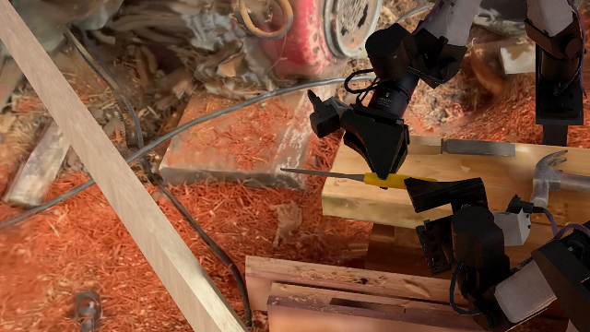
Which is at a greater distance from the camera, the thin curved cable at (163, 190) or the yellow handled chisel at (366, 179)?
The thin curved cable
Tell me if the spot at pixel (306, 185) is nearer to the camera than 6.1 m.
Yes
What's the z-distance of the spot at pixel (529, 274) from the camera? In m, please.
1.79 m
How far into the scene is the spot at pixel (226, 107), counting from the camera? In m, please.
2.81 m
